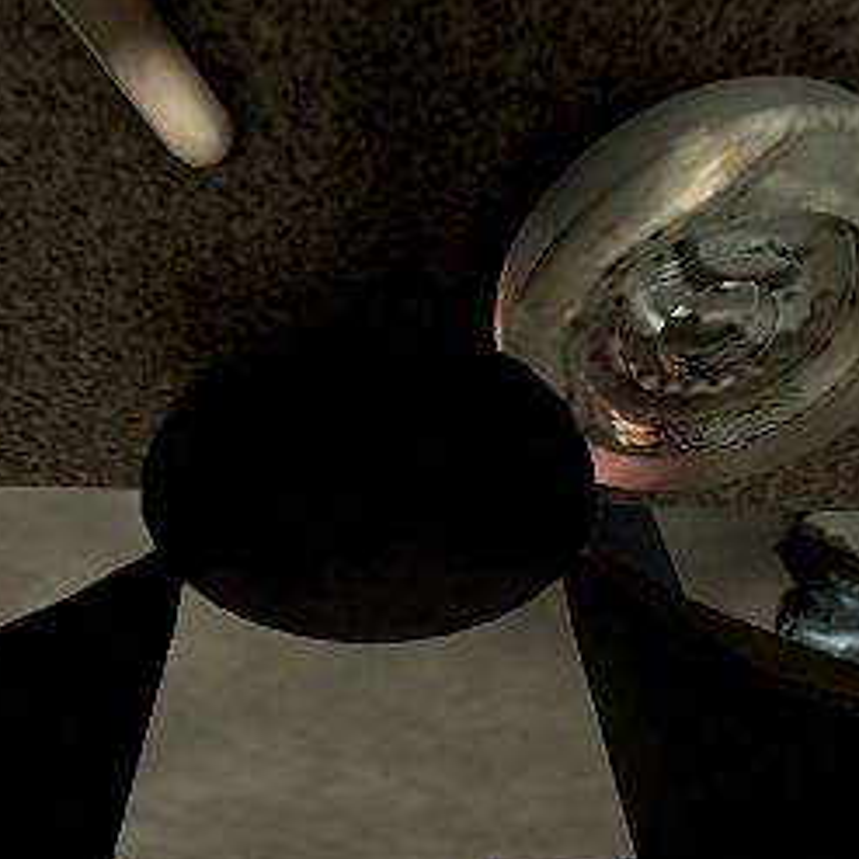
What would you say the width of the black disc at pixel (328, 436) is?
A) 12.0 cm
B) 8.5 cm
B

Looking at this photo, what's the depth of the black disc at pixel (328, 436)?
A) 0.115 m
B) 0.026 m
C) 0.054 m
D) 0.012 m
A

